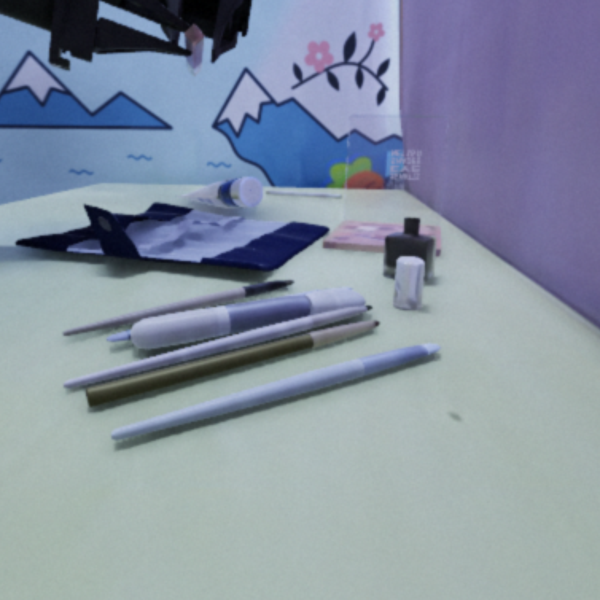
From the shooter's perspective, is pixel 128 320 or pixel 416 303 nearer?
pixel 128 320

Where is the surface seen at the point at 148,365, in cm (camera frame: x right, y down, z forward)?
(-6.5, 2.8, 19.5)

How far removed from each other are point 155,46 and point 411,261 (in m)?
0.273

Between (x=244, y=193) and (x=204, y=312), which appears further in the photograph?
(x=244, y=193)

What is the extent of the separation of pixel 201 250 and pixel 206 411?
0.237m

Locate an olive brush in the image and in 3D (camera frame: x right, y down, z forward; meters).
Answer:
(148, 381), at (-0.059, 0.032, 0.177)

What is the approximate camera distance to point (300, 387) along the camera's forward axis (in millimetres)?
176

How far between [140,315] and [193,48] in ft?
0.808

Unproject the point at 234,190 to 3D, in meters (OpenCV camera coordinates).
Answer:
(-0.082, -0.138, 0.563)

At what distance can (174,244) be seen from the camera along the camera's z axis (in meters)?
0.401

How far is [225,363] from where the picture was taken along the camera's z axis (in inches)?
7.60

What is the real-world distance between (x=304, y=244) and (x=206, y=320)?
8.02 inches

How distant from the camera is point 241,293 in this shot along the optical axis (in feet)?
0.915

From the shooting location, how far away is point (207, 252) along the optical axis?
1.213 feet

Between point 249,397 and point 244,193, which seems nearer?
point 249,397

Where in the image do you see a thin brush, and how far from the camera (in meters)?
(323, 319), 0.238 meters

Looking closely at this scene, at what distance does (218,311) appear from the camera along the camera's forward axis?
0.733 feet

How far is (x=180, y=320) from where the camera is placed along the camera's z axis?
0.701 feet

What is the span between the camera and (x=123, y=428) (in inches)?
5.90
